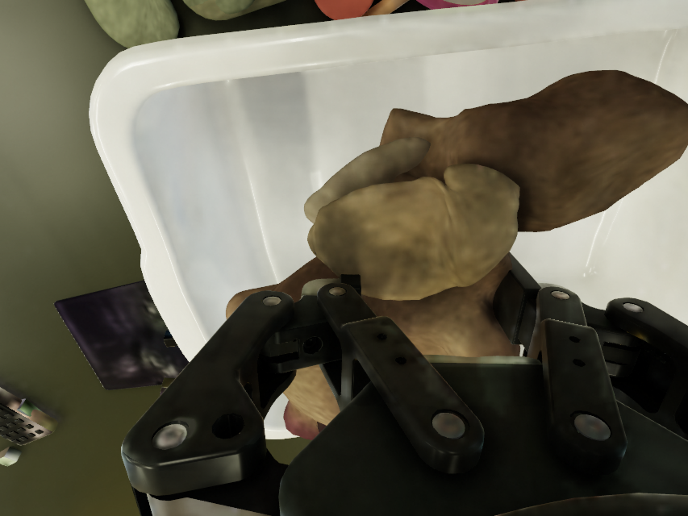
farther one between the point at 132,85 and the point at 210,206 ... The point at 210,206
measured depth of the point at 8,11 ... 23cm
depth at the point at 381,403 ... 8cm
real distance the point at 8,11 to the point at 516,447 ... 31cm
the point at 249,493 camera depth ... 7cm
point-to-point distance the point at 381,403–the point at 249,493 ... 3cm
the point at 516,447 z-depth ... 7cm
